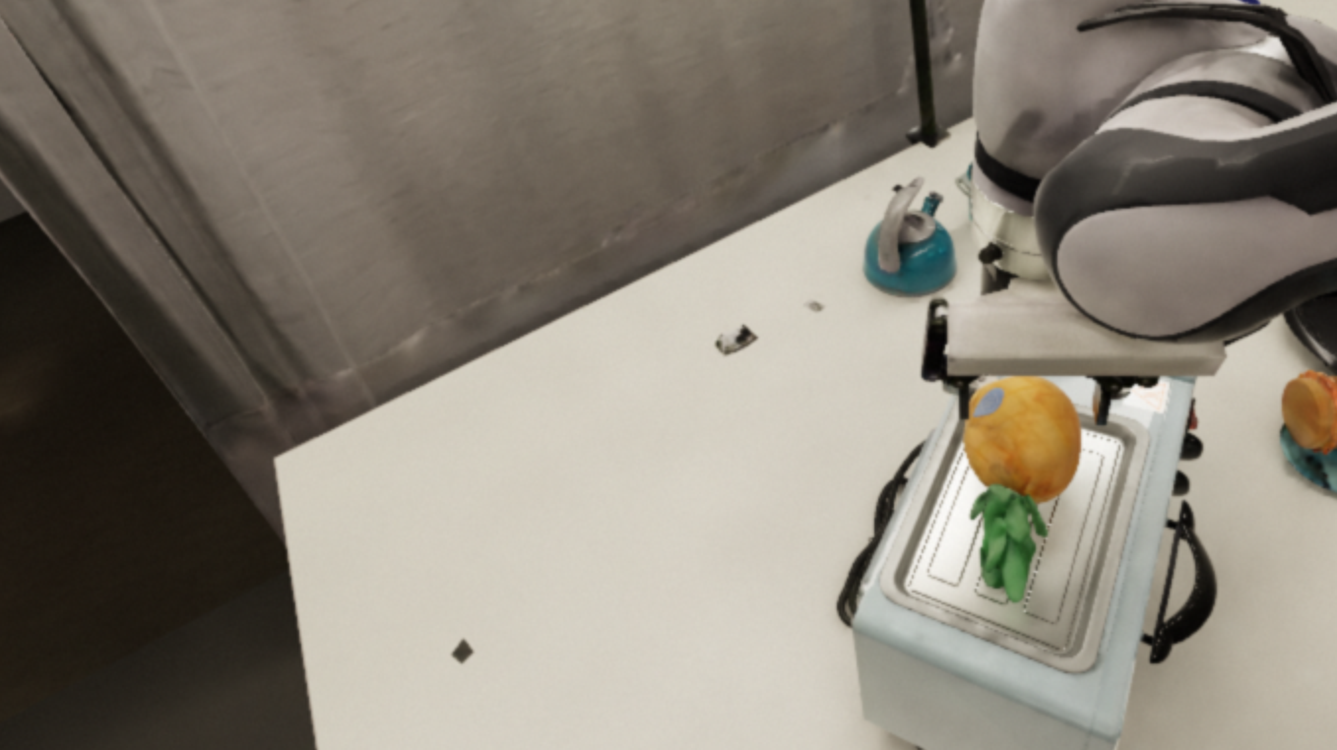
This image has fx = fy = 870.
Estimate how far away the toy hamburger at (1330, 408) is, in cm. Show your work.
Physical size ≈ 7.4 cm
Edge pixels: (1323, 453), (1335, 378)
Size in pixels = sqrt((1335 - 1323)^2 + (453 - 378)^2) = 76 px
Depth = focal length * physical size / size in pixels = 870 * 7.4 / 76 = 84.7 cm
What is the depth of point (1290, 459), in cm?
86.0
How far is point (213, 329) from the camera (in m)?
1.321
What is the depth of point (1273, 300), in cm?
32.8
